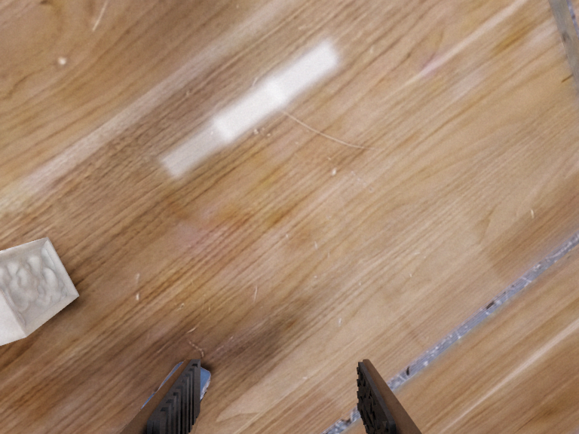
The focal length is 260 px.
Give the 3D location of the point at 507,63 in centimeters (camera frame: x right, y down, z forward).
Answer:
(19.3, -13.6, 23.0)

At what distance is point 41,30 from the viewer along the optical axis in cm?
17.2

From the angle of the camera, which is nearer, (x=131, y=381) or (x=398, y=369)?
(x=131, y=381)

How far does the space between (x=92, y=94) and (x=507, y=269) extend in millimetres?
406

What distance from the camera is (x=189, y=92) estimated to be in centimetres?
19.3

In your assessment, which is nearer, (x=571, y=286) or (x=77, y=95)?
(x=77, y=95)

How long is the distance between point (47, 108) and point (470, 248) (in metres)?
0.375

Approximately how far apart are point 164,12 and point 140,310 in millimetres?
227

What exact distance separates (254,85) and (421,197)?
0.176 meters

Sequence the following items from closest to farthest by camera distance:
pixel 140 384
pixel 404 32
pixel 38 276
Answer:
pixel 38 276 → pixel 404 32 → pixel 140 384

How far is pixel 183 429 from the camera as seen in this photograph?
101 mm

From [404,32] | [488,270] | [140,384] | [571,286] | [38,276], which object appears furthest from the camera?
[571,286]

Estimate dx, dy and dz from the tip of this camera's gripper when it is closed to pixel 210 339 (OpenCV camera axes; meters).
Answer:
(-0.065, 0.032, 0.113)

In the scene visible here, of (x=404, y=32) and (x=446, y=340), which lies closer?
(x=404, y=32)

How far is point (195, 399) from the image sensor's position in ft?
0.375

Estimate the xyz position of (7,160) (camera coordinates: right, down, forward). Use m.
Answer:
(-0.199, -0.040, 0.183)

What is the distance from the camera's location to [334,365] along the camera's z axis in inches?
10.27

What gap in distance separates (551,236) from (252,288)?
316 millimetres

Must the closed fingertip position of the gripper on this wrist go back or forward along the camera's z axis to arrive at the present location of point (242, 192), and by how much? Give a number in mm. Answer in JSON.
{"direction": "forward", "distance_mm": 93}

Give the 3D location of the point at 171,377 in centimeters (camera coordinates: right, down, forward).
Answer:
(-4.8, 6.6, 10.7)

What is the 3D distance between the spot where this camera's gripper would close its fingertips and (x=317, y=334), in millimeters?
139

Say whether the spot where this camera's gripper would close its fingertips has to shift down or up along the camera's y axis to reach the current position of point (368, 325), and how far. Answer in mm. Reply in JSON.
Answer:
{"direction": "down", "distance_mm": 30}

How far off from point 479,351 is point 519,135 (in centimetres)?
23.1

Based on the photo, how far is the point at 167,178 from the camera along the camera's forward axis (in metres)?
0.202

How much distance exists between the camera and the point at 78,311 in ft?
0.690

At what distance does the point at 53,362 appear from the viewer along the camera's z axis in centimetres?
21.5

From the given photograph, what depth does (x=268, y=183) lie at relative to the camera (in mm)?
216
